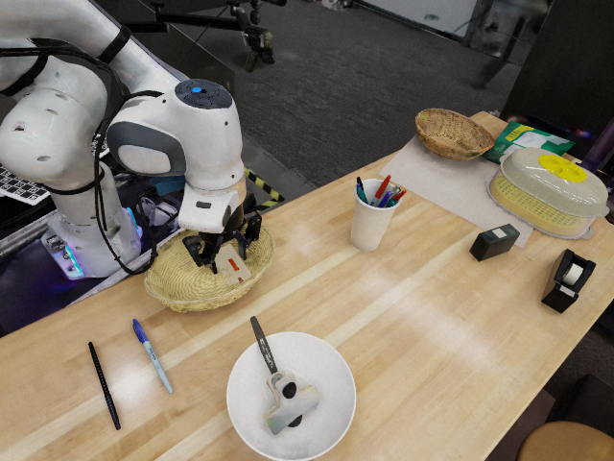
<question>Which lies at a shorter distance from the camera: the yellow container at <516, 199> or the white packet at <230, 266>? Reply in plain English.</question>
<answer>The white packet is closer.</answer>
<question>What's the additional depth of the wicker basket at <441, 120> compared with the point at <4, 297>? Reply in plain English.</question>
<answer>That's about 39.3 centimeters.</answer>
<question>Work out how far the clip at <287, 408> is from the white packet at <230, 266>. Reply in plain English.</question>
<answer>I get 29.6 centimeters.</answer>
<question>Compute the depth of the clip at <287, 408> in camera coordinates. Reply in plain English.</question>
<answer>Estimated at 54.9 centimeters.</answer>
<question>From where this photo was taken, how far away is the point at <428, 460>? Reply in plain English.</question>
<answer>I'd estimate 56.4 centimeters.</answer>
